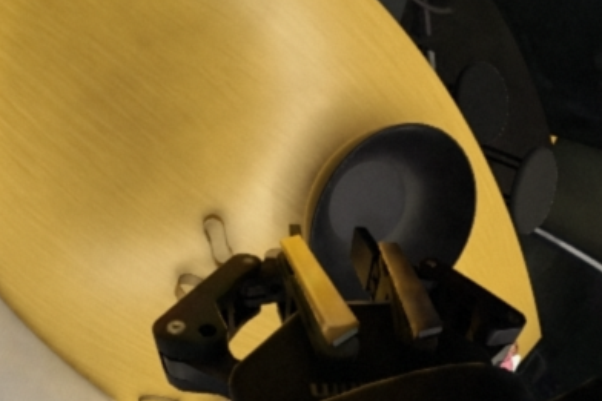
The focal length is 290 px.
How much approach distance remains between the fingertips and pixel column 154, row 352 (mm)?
57 millimetres.
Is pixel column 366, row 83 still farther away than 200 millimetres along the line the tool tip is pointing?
No.
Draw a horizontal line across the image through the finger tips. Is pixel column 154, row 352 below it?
Yes.
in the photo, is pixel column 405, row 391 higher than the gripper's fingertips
No.
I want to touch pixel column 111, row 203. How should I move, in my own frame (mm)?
Left 176 millimetres, up 5 millimetres, forward 58 millimetres.
